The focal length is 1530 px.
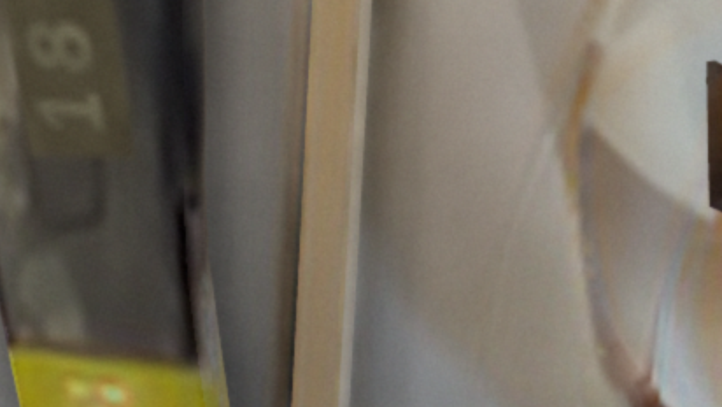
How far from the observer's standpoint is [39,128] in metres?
0.198

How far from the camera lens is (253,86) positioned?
21.7 centimetres

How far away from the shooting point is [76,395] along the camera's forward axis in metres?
0.205

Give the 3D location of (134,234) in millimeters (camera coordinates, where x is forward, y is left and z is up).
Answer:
(200, 29, -4)

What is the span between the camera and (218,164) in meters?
0.219

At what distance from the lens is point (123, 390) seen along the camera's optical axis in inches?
8.03

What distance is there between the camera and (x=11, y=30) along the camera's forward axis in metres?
0.197

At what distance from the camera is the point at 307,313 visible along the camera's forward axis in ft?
0.708

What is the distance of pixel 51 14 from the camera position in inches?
7.72

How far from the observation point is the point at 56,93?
197mm

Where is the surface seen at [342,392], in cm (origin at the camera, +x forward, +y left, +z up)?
(22.2, 0.3, -2.7)

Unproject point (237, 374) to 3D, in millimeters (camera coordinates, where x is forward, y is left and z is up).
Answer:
(224, 18, -25)
